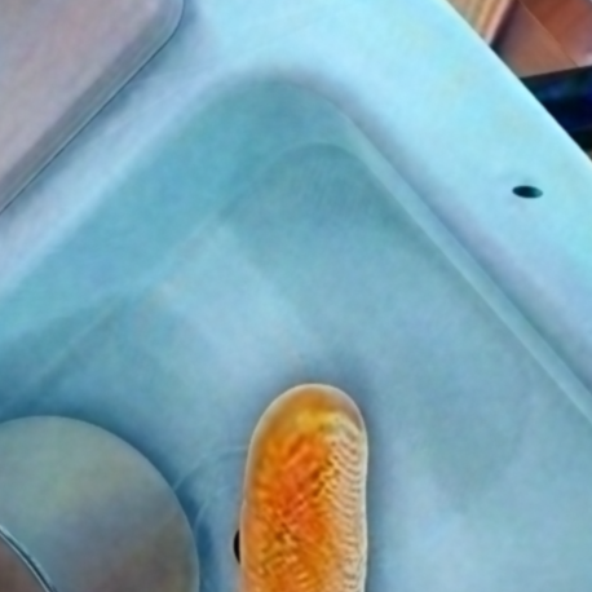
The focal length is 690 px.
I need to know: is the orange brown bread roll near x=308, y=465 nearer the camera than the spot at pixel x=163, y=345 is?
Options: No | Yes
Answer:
Yes
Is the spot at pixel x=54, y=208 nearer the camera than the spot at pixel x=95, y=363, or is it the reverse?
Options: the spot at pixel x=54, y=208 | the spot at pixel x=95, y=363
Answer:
the spot at pixel x=54, y=208
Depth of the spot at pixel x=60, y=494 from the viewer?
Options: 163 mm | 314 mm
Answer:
163 mm
